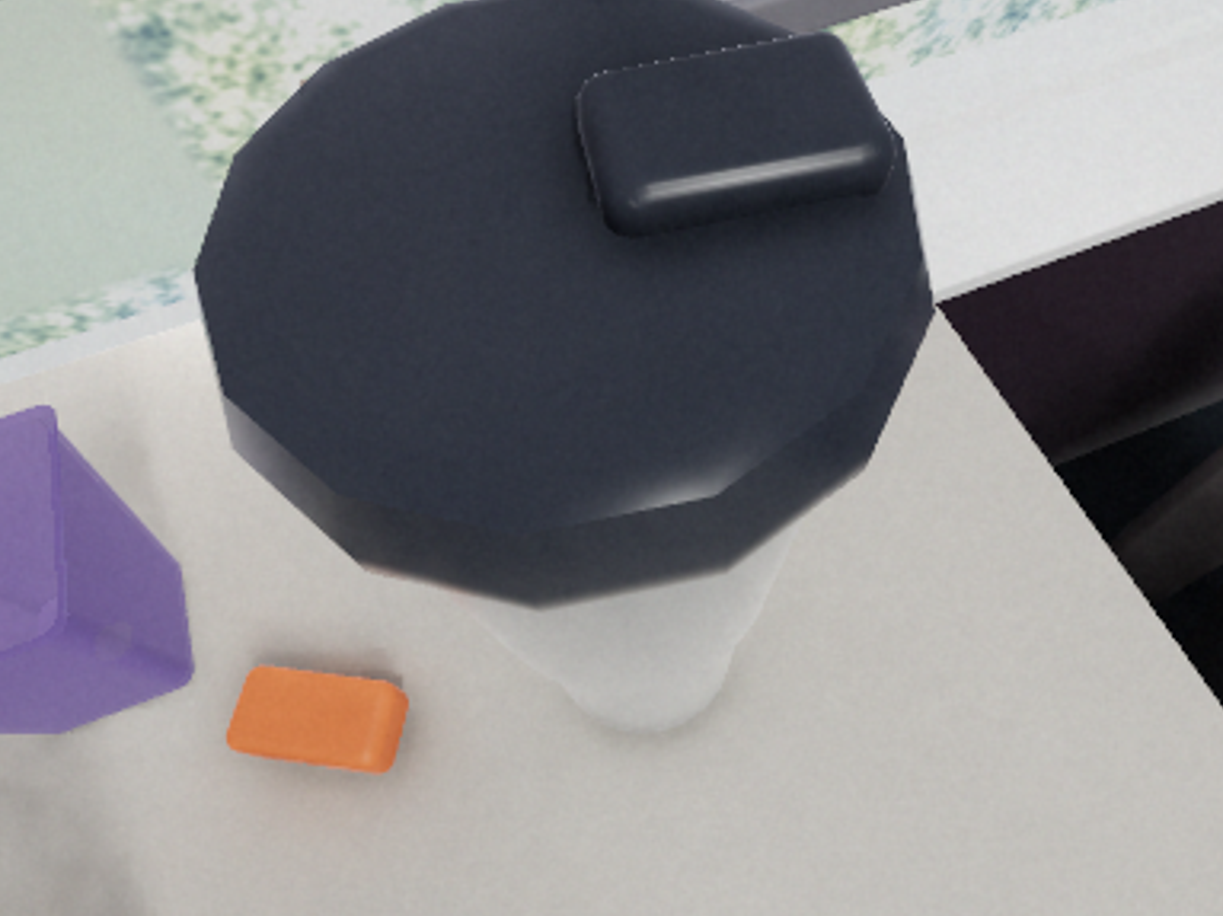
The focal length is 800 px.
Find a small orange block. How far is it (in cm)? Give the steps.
Location: (288, 716)
Edges: (236, 707), (402, 730)
Size in pixels = √((402 - 236)² + (730 - 707)²) = 168 px
Physical size ≈ 5.3 cm
Distance from the camera = focal length · physical size / size in pixels = 800 · 5.3 / 168 = 25.2 cm
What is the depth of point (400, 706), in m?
0.27
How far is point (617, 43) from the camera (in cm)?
10.8
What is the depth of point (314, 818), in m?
0.26
